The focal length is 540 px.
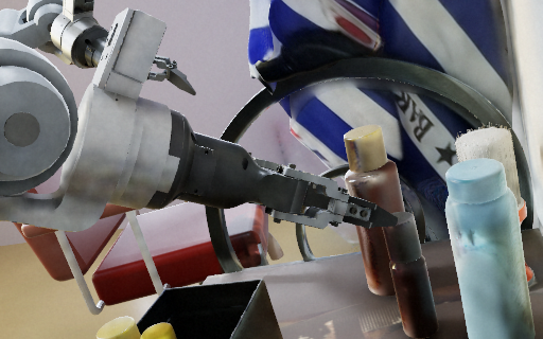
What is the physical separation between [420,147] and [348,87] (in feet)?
0.363

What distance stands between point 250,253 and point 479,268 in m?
1.139

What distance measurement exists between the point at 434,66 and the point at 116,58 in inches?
14.98

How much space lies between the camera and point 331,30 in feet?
1.924

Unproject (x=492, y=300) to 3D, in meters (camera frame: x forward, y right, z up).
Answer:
(0.429, 0.175, -0.104)

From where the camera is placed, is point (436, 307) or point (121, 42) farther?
point (436, 307)

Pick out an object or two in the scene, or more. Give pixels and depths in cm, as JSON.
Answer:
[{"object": "dark capped bottle", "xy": [409, 278], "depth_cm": 47.3}, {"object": "light blue bottle", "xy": [474, 242], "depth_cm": 41.8}]

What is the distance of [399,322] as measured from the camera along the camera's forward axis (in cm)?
52.6

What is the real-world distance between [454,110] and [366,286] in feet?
0.720

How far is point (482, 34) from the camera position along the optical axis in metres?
0.563

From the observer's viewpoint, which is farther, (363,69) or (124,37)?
(363,69)

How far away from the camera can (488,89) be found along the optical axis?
1.936ft

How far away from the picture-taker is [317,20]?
579mm

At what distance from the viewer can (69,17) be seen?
0.852m

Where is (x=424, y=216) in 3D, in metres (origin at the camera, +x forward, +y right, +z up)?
(0.676, 0.191, -0.059)

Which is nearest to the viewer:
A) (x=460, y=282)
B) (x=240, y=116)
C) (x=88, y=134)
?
(x=88, y=134)

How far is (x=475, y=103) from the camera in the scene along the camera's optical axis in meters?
0.587

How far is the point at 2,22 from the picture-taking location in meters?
0.892
